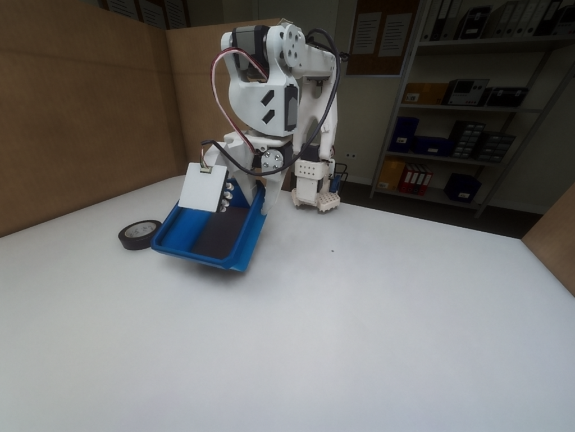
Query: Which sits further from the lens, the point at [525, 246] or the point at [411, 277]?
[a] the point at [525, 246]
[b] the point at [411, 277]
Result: a
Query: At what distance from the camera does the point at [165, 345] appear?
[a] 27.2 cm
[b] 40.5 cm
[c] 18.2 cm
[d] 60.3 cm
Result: c
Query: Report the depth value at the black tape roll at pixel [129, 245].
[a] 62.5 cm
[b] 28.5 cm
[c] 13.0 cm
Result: b
